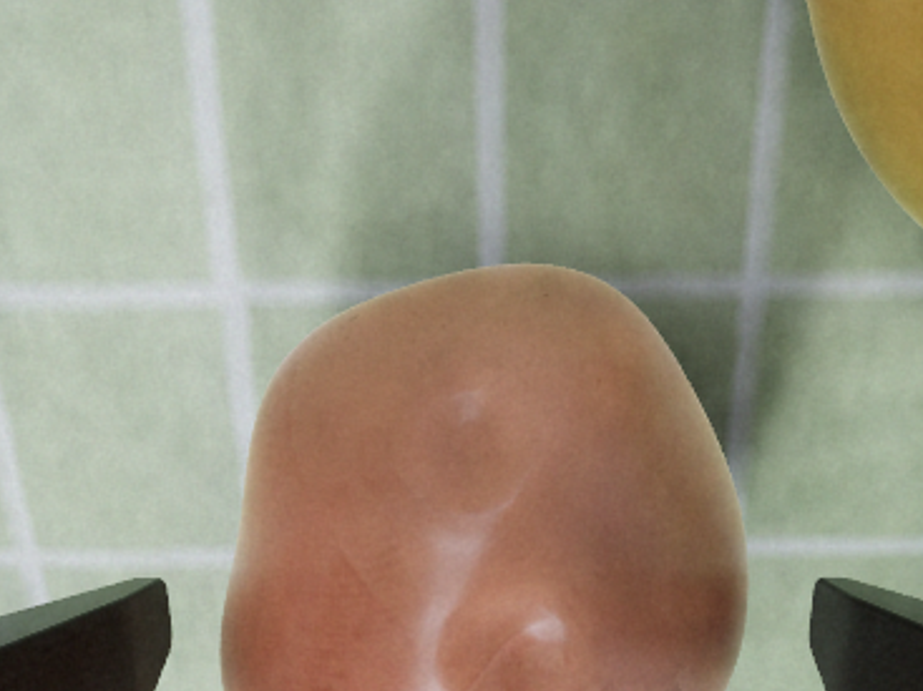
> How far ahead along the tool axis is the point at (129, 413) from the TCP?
About 28 mm
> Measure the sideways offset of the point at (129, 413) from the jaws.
Left 56 mm
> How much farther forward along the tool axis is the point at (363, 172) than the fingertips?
About 25 mm
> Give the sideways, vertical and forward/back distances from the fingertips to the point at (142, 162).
Left 49 mm / up 56 mm / forward 24 mm
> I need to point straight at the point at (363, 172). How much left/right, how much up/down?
Left 18 mm / up 54 mm
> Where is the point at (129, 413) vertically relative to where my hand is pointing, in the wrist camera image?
Up 17 mm
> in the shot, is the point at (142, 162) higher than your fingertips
Yes
